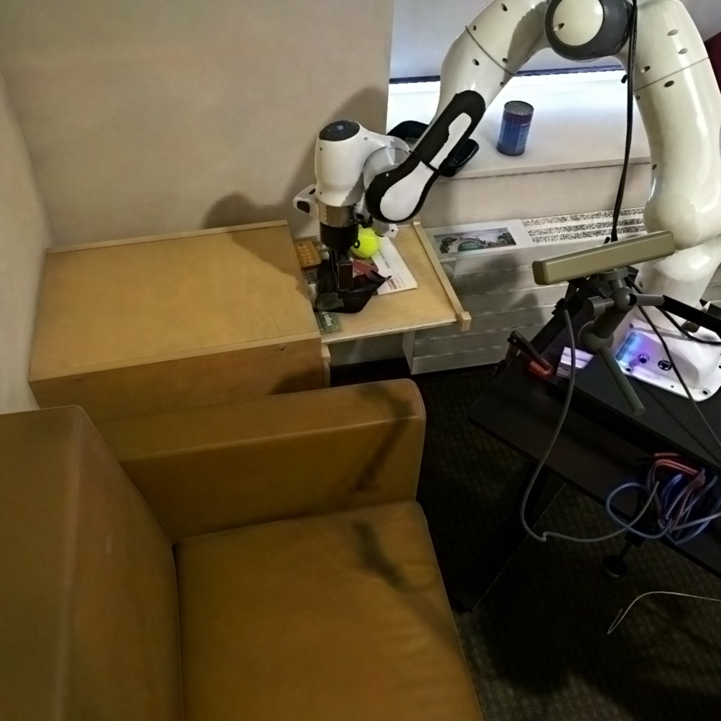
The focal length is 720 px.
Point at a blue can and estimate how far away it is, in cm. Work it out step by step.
Location: (517, 143)
Edges: (500, 125), (528, 131)
Size in pixels = √((528 − 500)² + (131 − 125)²) = 29 px
Physical size ≈ 7.3 cm
Distance = focal length × physical size / size in pixels = 720 × 7.3 / 29 = 181.2 cm
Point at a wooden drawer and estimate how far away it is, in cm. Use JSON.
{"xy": [422, 310], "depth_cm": 155.1}
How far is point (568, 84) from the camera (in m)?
2.120
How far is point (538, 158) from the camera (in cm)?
183.0
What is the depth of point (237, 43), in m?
1.456
